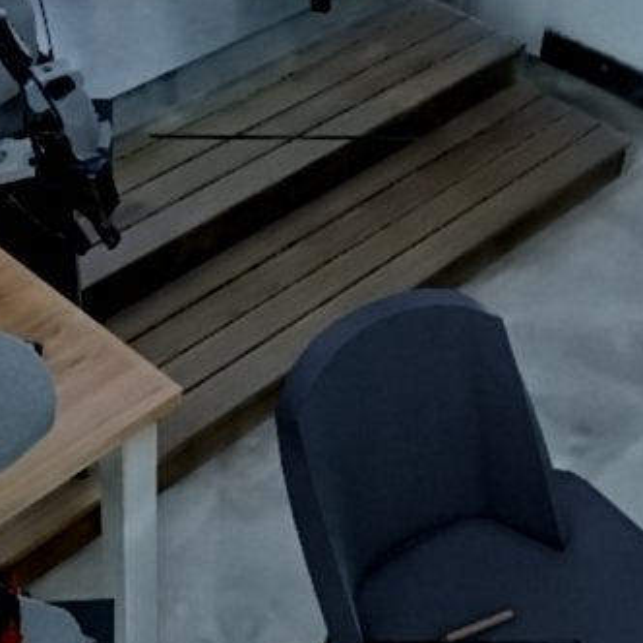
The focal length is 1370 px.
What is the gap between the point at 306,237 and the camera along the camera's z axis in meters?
2.906

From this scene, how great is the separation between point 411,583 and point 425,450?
168 millimetres

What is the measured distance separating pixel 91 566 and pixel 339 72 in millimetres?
1375

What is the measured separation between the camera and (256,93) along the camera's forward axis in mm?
3104

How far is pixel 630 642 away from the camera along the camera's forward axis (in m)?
1.729

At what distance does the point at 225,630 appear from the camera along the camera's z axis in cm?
227.7

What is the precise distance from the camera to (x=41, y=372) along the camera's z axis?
1.084m

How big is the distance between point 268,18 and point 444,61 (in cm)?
43.6

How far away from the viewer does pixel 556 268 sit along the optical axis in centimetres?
303.0

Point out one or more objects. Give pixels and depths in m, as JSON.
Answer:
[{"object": "grey chair", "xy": [446, 518], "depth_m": 1.844}]

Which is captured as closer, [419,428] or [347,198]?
[419,428]

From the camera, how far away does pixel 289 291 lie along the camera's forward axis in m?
2.756

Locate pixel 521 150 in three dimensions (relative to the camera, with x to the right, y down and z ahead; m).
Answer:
(0.466, -0.399, 3.185)

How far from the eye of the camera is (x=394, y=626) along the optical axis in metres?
1.721

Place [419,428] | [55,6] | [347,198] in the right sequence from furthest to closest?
[55,6] > [347,198] > [419,428]

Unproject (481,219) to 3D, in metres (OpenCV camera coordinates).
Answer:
(0.346, -0.221, 2.975)

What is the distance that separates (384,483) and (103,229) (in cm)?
49.0

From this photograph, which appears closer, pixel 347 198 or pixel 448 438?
pixel 448 438
